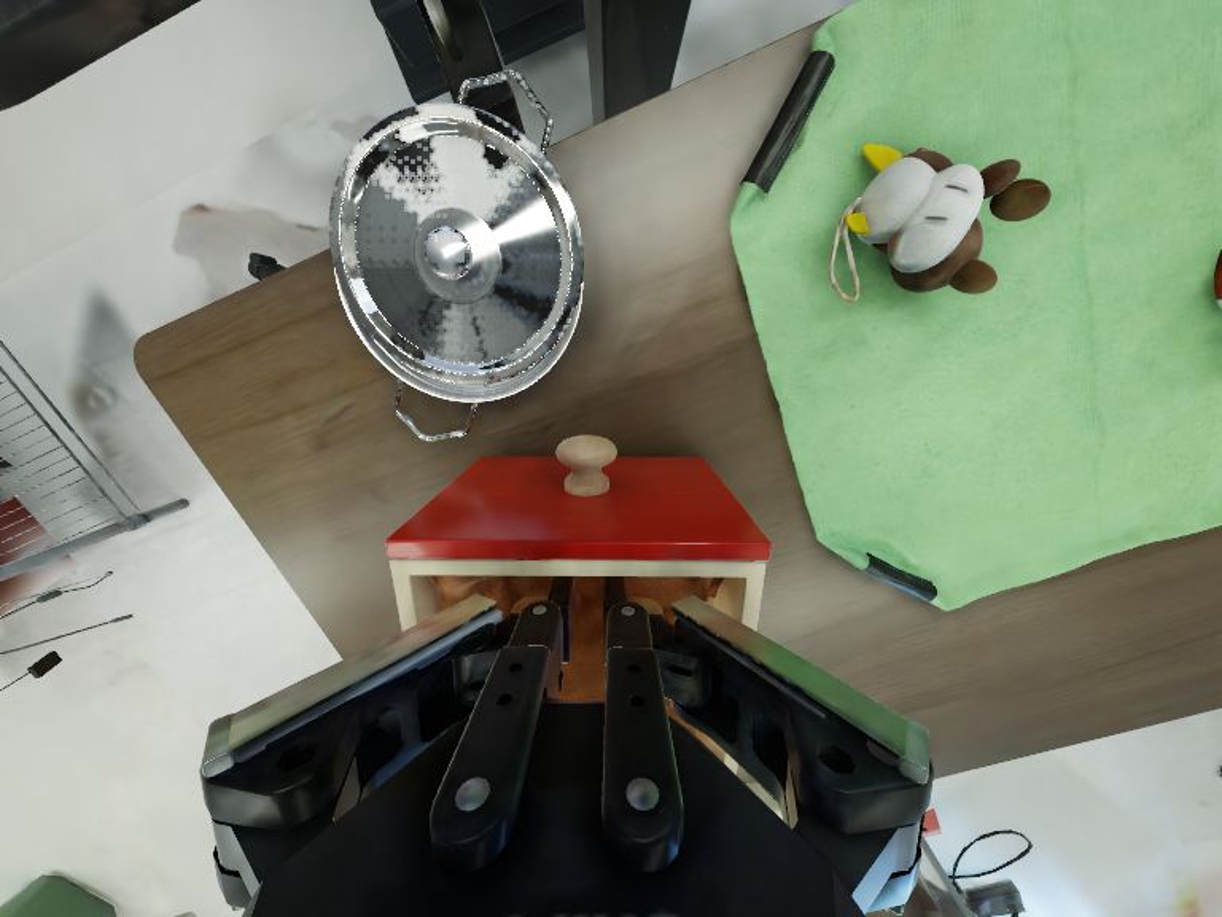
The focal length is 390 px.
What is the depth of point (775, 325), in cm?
18.7
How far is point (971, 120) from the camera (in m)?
0.16
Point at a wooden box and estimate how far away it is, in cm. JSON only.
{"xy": [478, 532], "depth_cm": 11.8}
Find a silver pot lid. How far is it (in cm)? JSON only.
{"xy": [408, 209], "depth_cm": 14.6}
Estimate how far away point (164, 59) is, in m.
0.73
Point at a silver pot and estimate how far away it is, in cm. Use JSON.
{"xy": [406, 371], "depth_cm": 16.8}
